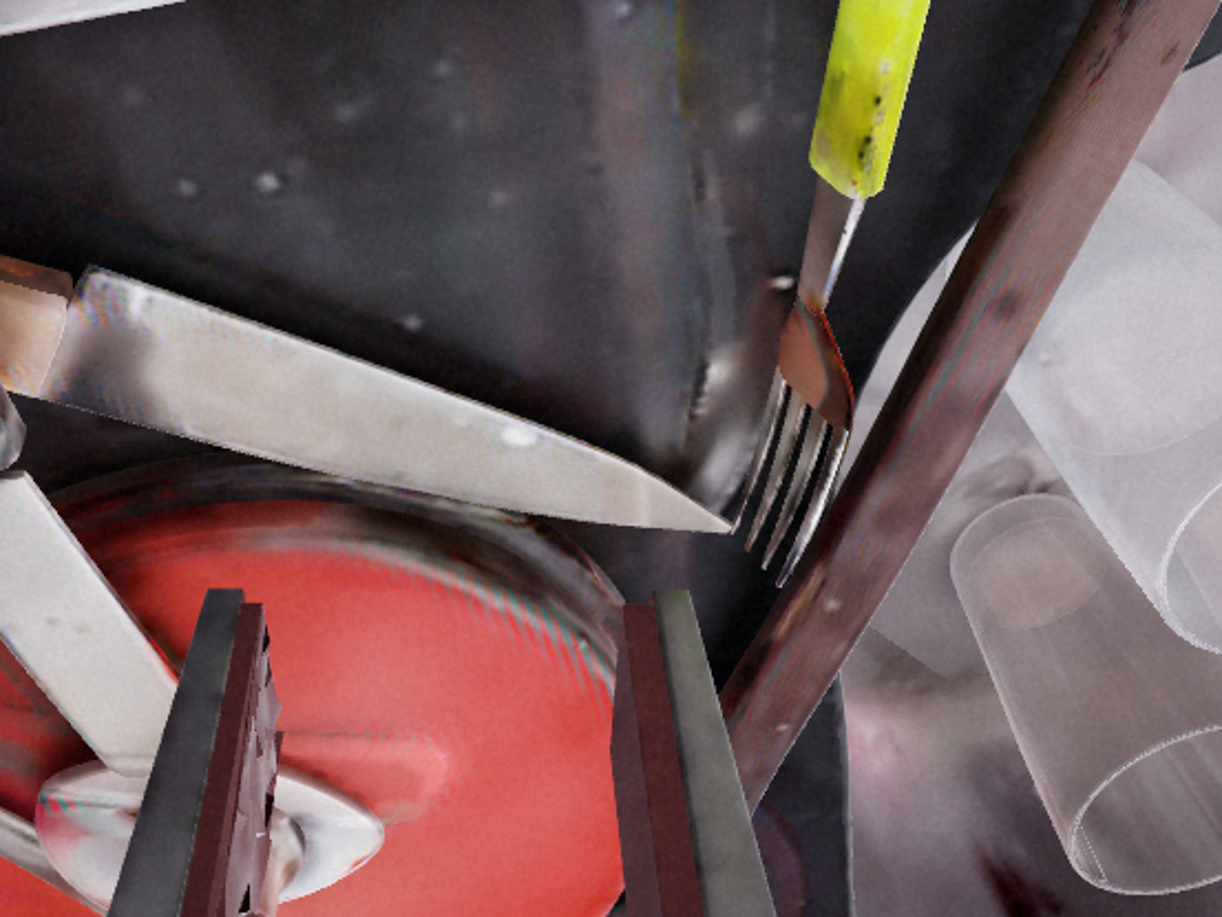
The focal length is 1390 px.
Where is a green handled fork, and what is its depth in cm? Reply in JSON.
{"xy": [858, 82], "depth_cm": 19.7}
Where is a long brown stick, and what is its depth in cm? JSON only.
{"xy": [984, 330], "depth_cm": 22.7}
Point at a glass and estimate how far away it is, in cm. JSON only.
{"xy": [1092, 670], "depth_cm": 37.9}
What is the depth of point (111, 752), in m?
0.240
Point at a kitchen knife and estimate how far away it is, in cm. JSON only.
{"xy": [504, 460], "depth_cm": 24.7}
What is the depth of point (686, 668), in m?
0.125
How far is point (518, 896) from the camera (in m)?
0.288
